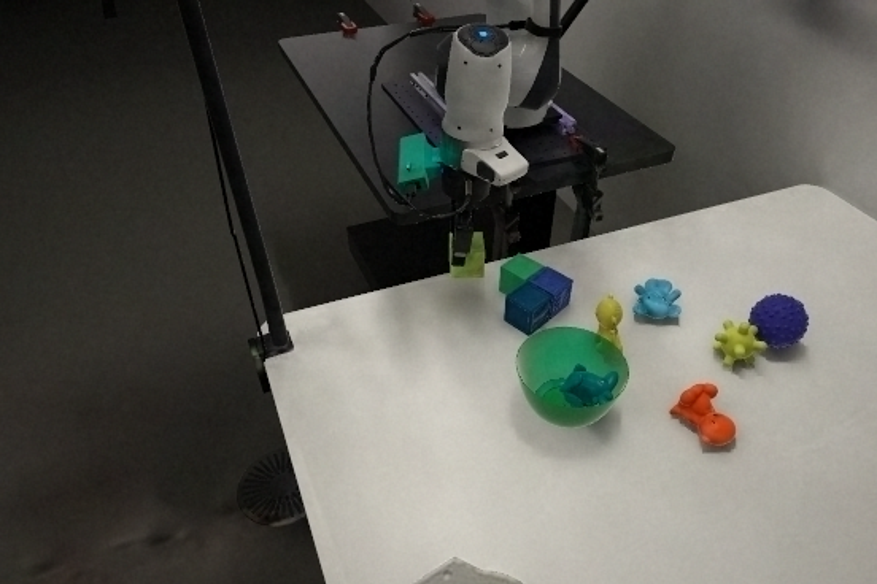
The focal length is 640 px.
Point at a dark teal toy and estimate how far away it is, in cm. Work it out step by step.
Location: (587, 383)
Edge pixels: (564, 383), (611, 393)
Size in the image = sqrt((611 - 564)**2 + (393 - 383)**2) = 48 px
Physical size ~ 6.6 cm
Distance from the camera = focal length * physical size / size in the image = 640 * 6.6 / 48 = 88.0 cm
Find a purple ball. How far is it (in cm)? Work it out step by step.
Location: (792, 324)
Edge pixels: (772, 347), (785, 295)
Size in the image = sqrt((785 - 772)**2 + (347 - 295)**2) = 54 px
Physical size ~ 8.1 cm
Distance from the camera = focal length * physical size / size in the image = 640 * 8.1 / 54 = 96.0 cm
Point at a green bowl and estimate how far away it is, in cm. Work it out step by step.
Location: (539, 381)
Edge pixels: (530, 335), (606, 410)
Size in the image = sqrt((606 - 530)**2 + (410 - 335)**2) = 107 px
Physical size ~ 15.3 cm
Distance from the camera = focal length * physical size / size in the image = 640 * 15.3 / 107 = 91.5 cm
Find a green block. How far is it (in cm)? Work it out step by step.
Location: (520, 272)
Edge pixels: (498, 284), (532, 260)
Size in the image = sqrt((532 - 498)**2 + (284 - 260)**2) = 42 px
Physical size ~ 6.9 cm
Distance from the camera = focal length * physical size / size in the image = 640 * 6.9 / 42 = 105.1 cm
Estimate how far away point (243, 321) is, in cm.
193.4
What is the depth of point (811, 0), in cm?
131.2
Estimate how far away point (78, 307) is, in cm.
196.5
